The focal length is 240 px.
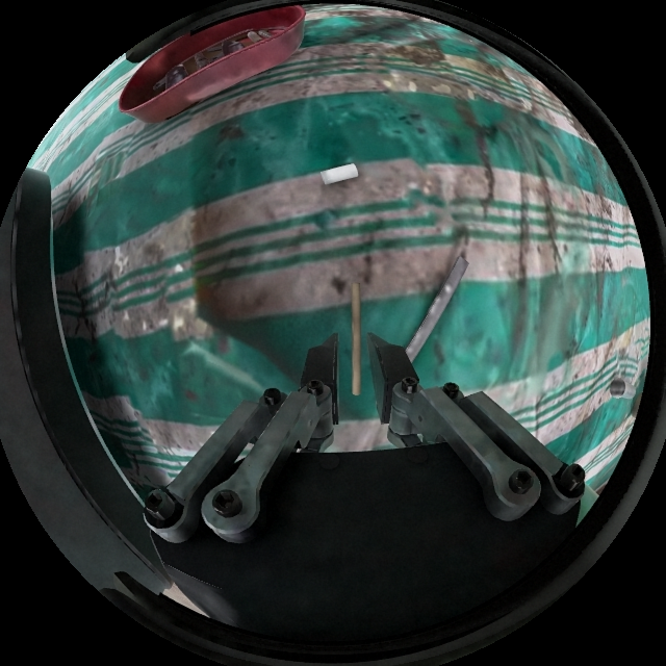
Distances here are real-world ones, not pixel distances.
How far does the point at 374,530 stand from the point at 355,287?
0.127 m

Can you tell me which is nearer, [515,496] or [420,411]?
[515,496]

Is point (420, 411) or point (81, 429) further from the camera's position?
point (81, 429)

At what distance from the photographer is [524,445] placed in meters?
0.036

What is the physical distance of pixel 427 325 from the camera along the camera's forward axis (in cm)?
14.6

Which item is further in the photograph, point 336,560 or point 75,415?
point 75,415

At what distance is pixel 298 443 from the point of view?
0.054 metres

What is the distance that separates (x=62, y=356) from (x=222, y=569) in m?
0.221

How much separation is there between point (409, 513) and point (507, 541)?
21 mm

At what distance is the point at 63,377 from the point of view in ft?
0.339

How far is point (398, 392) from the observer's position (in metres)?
0.070

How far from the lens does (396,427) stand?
74mm

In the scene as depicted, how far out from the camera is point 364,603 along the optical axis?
1.9 cm

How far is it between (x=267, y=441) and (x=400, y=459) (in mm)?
29

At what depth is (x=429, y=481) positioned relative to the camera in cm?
4.0

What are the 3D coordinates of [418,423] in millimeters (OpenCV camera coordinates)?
(24, 25, 61)

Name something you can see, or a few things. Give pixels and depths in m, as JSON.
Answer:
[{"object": "small white cylinder", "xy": [326, 176], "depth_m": 0.128}]

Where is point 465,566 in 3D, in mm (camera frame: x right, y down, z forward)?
(22, 38, 21)
